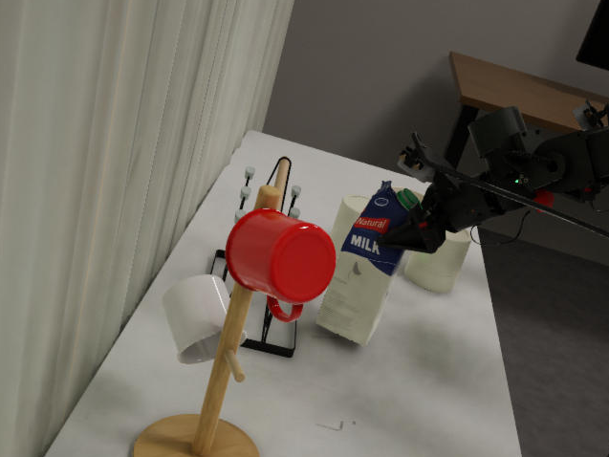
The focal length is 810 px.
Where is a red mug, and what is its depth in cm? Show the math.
Pixel: (294, 266)
Opposite edges: (239, 219), (321, 293)
Span in the image = sqrt((321 - 239)**2 + (293 - 219)**2) = 110 px
Actual span ~ 9.5 cm
Distance = focal length * actual span / span in the image = 810 * 9.5 / 110 = 70.0 cm
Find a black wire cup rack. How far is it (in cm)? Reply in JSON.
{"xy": [281, 351], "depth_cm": 104.4}
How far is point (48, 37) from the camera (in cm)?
50.3
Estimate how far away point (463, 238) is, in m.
1.302
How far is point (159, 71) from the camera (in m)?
0.809
